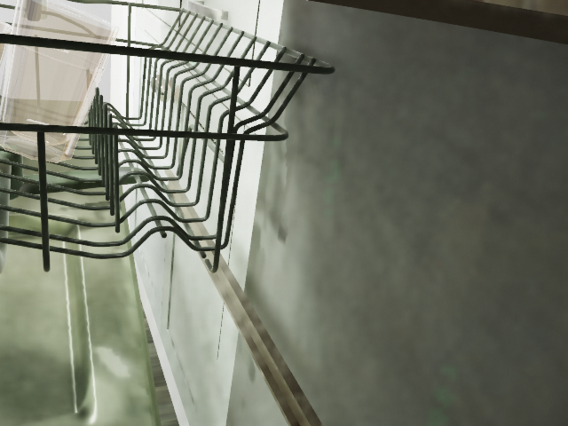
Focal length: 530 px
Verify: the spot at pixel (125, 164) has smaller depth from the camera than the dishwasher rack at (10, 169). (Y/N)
N
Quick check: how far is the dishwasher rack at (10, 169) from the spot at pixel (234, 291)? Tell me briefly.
Close to 235 mm.
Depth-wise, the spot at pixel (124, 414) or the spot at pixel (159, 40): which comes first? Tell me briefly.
The spot at pixel (124, 414) is the nearer one.
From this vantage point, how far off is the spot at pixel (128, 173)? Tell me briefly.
The spot at pixel (128, 173) sits about 461 mm away.
